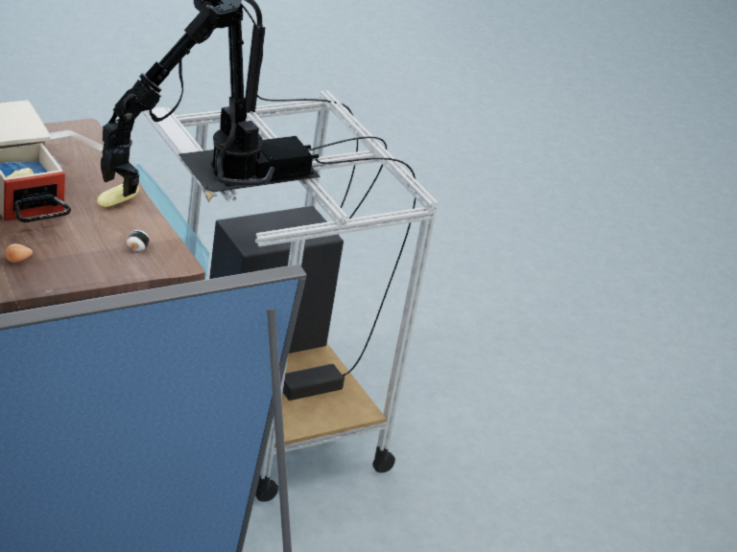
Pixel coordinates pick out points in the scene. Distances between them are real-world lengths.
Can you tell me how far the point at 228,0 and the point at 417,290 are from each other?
0.767 metres

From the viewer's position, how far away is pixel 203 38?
2.877 metres

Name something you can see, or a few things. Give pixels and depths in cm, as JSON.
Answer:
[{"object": "drawer", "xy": [32, 192], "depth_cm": 287.6}]

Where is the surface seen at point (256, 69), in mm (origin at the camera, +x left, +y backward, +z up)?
(240, -3300, 444)

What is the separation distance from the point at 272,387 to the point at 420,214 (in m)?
0.558

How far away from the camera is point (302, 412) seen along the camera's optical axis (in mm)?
3418

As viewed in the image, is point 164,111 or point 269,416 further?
point 164,111

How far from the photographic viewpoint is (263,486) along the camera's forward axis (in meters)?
3.369

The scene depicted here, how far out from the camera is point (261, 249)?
3.390 meters

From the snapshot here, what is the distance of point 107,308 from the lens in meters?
2.570

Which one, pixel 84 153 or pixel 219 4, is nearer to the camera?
pixel 219 4

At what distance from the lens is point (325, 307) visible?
140.16 inches

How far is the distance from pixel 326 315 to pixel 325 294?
0.063 m

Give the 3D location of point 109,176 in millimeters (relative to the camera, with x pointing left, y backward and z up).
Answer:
(503, -2993, 193)

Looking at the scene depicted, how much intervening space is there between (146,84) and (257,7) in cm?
43.2

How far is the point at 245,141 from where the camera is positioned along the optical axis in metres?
3.009

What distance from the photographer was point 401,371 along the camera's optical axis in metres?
3.381

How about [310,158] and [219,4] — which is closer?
[219,4]
